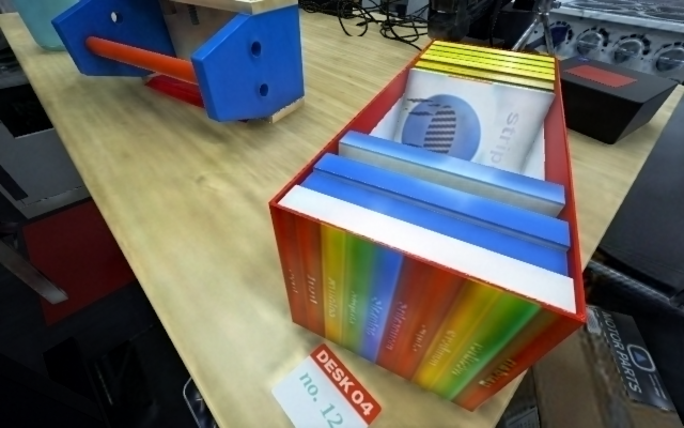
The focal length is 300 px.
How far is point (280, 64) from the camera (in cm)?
33.3
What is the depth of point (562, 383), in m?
0.64
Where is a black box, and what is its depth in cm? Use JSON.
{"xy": [604, 108], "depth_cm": 32.4}
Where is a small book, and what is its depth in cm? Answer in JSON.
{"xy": [344, 167], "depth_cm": 13.2}
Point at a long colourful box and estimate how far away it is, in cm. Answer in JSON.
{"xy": [359, 284], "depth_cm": 12.0}
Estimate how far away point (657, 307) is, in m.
1.09
